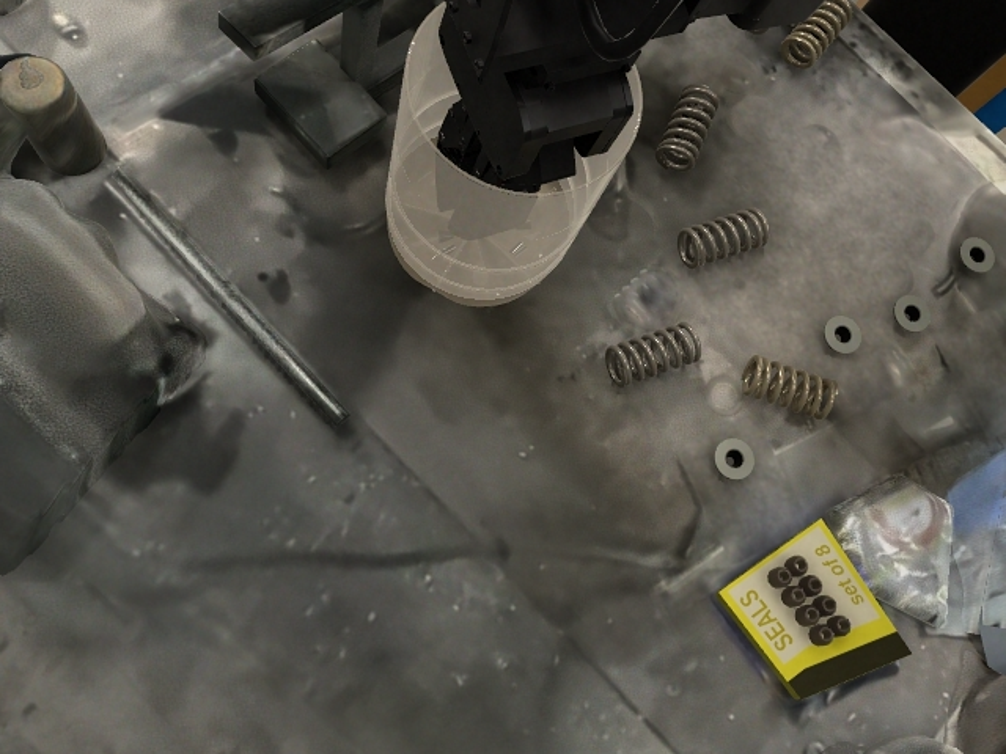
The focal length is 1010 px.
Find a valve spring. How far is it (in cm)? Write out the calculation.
Location: (752, 242)
Opposite edges: (679, 251), (768, 223)
Size in the image = √((768 − 679)² + (251 − 223)²) = 93 px
True size ≈ 5.7 cm
Depth = focal length × true size ÷ size in the image = 1010 × 5.7 ÷ 93 = 61.9 cm
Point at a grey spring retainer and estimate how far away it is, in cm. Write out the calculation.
Location: (909, 307)
Opposite edges: (897, 300), (925, 328)
Size in the image = √((925 − 897)² + (328 − 300)²) = 40 px
True size ≈ 2.5 cm
Depth = focal length × true size ÷ size in the image = 1010 × 2.5 ÷ 40 = 63.1 cm
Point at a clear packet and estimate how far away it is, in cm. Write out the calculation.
Location: (896, 542)
Opposite edges: (869, 487), (946, 601)
Size in the image = √((946 − 869)² + (601 − 487)²) = 138 px
True size ≈ 7.8 cm
Depth = focal length × true size ÷ size in the image = 1010 × 7.8 ÷ 138 = 57.1 cm
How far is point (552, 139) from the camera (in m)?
0.429
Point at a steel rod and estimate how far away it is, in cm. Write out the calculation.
Location: (305, 373)
Opposite edges: (116, 169), (343, 421)
Size in the image = √((343 − 116)² + (421 − 169)²) = 339 px
True size ≈ 19.7 cm
Depth = focal length × true size ÷ size in the image = 1010 × 19.7 ÷ 339 = 58.7 cm
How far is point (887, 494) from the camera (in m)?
0.608
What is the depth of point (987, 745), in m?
0.580
